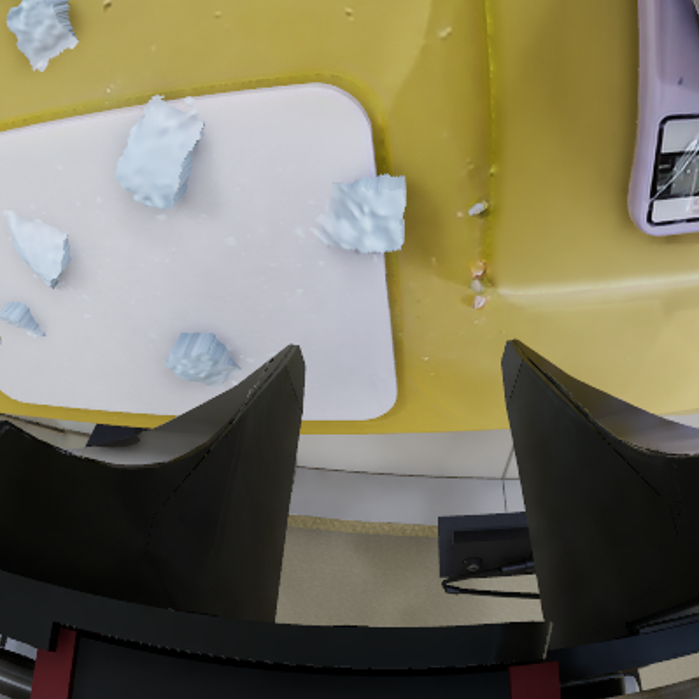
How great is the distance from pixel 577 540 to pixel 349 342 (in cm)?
22.1

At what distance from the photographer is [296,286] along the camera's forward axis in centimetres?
28.3

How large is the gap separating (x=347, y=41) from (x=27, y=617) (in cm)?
22.8

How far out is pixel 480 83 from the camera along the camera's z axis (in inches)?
8.26

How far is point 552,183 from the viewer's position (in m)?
0.237

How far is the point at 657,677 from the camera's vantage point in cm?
54.3

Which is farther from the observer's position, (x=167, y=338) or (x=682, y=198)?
(x=167, y=338)

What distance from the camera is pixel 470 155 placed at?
233mm

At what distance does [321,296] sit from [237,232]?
2.15 inches

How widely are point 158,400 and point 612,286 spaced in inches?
11.38

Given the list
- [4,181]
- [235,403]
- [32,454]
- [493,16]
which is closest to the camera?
[32,454]

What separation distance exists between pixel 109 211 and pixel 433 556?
60.9 centimetres

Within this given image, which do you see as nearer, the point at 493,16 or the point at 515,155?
the point at 493,16

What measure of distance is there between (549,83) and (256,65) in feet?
0.419

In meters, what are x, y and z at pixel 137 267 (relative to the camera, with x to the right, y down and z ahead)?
(-0.116, -0.042, 0.286)

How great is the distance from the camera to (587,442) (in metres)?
0.084

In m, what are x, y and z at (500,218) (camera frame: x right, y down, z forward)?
(0.072, -0.062, 0.252)

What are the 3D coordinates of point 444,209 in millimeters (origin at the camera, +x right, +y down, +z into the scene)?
(45, -66, 253)

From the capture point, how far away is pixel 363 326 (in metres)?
0.296

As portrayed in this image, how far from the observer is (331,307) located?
0.289 meters

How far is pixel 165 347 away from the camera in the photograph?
0.324 meters

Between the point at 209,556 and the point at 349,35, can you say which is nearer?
the point at 209,556

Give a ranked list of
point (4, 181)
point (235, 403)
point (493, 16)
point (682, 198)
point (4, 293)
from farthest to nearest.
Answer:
1. point (4, 293)
2. point (4, 181)
3. point (682, 198)
4. point (493, 16)
5. point (235, 403)
